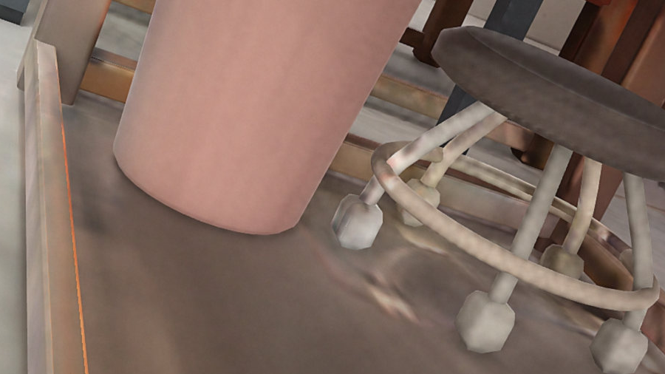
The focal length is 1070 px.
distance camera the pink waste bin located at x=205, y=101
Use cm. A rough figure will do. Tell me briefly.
Maybe 92 centimeters.

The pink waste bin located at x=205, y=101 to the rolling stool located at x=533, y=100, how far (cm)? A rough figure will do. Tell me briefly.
approx 28 centimeters

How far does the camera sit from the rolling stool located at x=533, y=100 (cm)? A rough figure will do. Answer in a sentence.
The camera is 93 centimeters from the rolling stool located at x=533, y=100.

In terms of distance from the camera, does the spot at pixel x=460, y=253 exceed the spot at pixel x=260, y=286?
Yes

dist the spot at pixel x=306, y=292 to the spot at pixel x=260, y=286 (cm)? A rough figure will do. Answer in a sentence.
It's about 5 centimeters.

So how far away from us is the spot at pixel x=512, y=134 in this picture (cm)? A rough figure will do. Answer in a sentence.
I'd estimate 175 centimeters.

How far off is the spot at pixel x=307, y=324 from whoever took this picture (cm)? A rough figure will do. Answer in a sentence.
It's roughly 86 centimeters from the lens.

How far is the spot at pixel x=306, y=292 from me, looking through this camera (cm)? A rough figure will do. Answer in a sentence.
The spot at pixel x=306, y=292 sits about 92 centimeters away.

